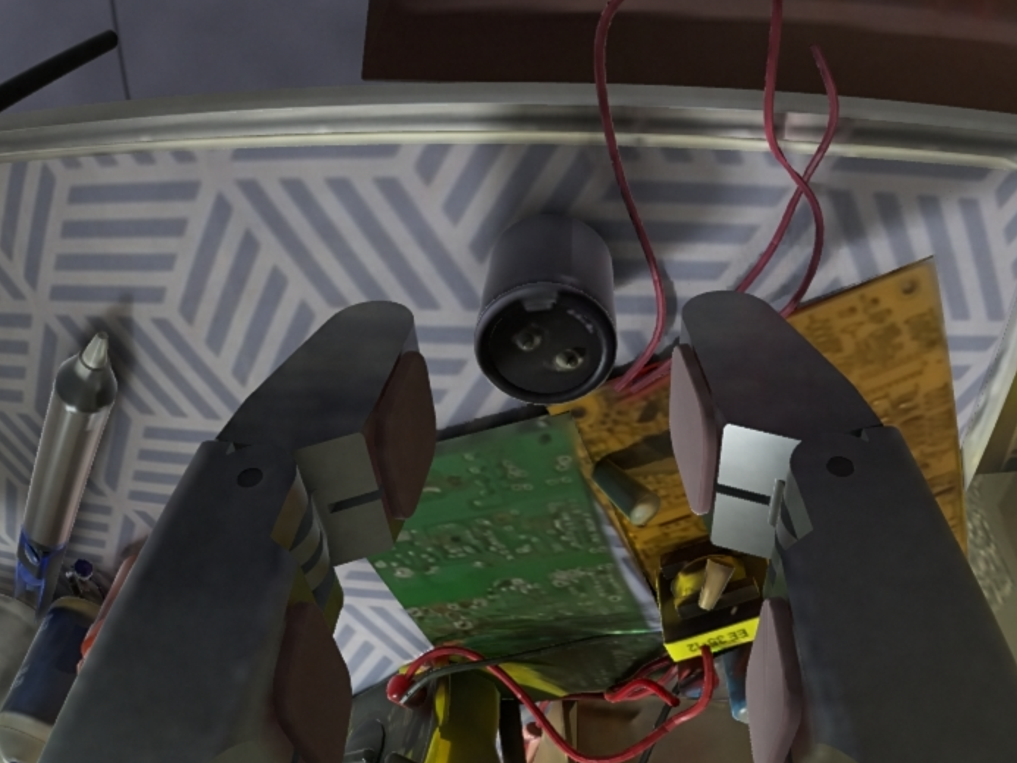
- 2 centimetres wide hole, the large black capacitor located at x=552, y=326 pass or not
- no
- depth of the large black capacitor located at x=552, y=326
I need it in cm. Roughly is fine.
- Close to 18 centimetres.
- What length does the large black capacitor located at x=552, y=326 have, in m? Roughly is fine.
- I make the large black capacitor located at x=552, y=326 about 0.05 metres.
